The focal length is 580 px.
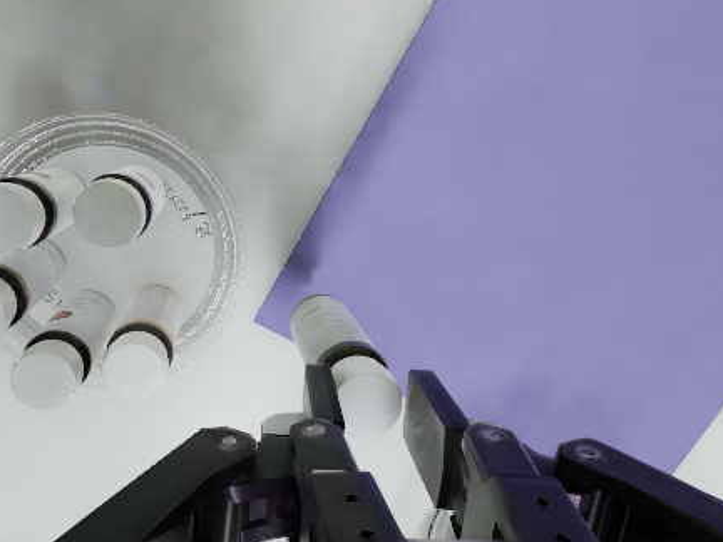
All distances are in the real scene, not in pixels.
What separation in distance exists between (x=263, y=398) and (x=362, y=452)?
0.062 m

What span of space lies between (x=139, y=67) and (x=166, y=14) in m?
0.024

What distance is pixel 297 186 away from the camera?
0.873ft

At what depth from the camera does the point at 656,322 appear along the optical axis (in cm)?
32.9

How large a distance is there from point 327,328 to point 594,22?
0.644ft

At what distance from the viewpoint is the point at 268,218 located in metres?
0.266

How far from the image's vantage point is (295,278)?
273 millimetres

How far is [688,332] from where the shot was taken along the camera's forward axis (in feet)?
1.100

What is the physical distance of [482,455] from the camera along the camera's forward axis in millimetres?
118

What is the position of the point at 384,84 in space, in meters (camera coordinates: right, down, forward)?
(0.008, -0.083, 0.266)

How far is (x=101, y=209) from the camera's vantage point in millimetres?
172

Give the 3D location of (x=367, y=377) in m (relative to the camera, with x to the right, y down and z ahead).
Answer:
(0.001, 0.030, 0.162)

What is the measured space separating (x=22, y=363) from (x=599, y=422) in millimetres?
293

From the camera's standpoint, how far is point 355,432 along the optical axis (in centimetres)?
16.5

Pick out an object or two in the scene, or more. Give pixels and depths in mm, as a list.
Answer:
- white bottle (317, 333): 194 mm
